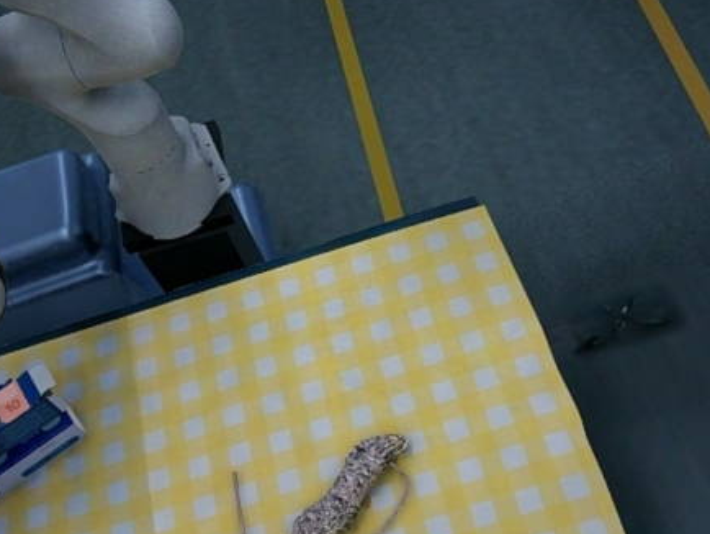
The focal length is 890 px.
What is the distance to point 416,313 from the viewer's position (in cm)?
122.5

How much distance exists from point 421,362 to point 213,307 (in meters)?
0.320

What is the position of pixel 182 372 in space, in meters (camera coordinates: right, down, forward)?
(-0.239, 0.146, 1.247)

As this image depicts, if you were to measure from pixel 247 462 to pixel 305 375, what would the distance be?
13.6 centimetres

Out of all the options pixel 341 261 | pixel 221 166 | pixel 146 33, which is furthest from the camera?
pixel 221 166

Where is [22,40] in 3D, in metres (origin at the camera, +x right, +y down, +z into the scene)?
(-0.398, -0.271, 1.071)

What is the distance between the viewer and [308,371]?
1.210 m

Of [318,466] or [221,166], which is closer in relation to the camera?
[318,466]

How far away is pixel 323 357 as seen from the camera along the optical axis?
121.6 cm

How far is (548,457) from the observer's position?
1082 mm

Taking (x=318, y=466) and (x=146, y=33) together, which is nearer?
(x=146, y=33)

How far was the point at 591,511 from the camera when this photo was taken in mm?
1039

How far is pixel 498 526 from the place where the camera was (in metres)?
1.051

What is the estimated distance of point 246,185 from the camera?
6.555 feet

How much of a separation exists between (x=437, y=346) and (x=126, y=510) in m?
0.453

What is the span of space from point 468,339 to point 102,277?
0.613m

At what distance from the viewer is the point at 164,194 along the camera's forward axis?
129.3 cm
